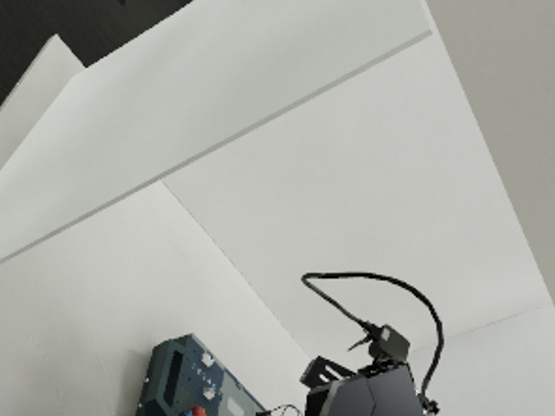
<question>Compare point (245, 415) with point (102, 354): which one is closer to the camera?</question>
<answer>point (102, 354)</answer>
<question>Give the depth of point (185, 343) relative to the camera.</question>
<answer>37.8 inches</answer>
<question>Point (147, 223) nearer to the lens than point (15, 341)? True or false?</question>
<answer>false</answer>
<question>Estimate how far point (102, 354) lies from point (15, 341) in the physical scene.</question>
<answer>6.4 inches</answer>
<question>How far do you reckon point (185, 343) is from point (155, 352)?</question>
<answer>2.6 inches</answer>
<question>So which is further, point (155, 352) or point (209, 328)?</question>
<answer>point (209, 328)</answer>
